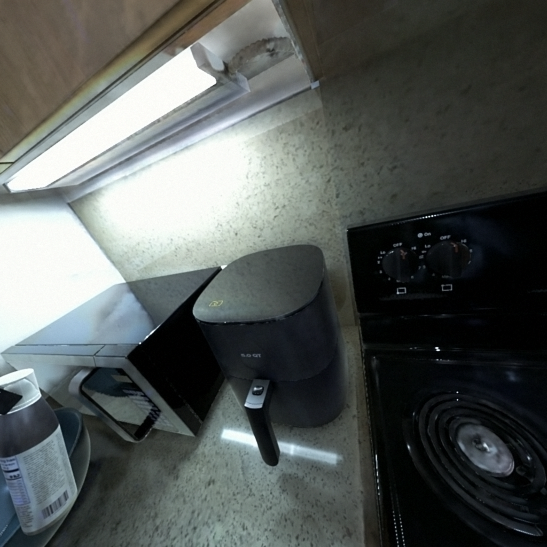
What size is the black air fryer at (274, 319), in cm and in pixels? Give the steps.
Physical span: about 24.3 cm
Endpoints: (204, 336), (335, 305)
Apparent span = sqrt((335 - 204)^2 + (336 - 305)^2) = 135 px
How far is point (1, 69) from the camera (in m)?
0.195
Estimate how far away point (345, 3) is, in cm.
30.2
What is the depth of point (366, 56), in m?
0.323
